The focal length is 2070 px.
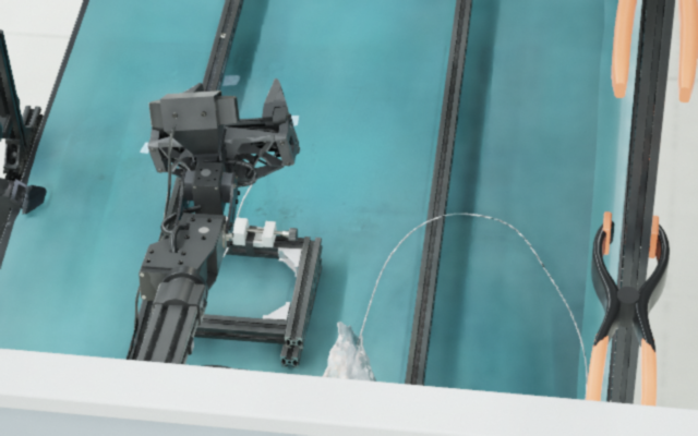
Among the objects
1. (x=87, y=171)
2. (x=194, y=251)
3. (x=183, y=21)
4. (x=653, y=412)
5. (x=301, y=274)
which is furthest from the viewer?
(x=183, y=21)

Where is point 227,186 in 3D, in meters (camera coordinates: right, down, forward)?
(-0.122, -0.031, 2.082)

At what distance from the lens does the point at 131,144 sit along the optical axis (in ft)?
8.489

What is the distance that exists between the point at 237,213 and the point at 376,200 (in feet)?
0.556

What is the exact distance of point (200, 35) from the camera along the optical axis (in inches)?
107.00

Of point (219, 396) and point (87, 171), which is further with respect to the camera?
point (87, 171)

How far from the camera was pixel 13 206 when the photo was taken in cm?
252.0

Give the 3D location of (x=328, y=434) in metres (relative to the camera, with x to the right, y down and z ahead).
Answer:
(-0.015, 0.159, 1.521)

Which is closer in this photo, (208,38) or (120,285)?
(120,285)

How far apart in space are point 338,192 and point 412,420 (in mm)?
1027

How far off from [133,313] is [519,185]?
19.45 inches

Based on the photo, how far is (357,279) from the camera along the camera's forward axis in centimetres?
242.4

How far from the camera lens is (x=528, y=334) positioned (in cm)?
235.9

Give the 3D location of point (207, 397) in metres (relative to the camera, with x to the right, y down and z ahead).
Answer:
(-0.104, 0.133, 1.531)

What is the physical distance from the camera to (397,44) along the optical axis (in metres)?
2.692

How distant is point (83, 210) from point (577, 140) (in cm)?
61.3

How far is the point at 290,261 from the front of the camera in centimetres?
241.9

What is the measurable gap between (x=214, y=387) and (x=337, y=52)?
1.201 metres

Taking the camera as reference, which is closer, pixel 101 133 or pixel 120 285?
pixel 120 285

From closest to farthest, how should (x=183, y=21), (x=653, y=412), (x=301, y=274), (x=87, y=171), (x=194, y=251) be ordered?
(x=653, y=412), (x=194, y=251), (x=301, y=274), (x=87, y=171), (x=183, y=21)

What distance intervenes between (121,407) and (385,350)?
845 millimetres

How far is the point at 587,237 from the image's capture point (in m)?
2.455

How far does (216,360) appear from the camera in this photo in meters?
2.351
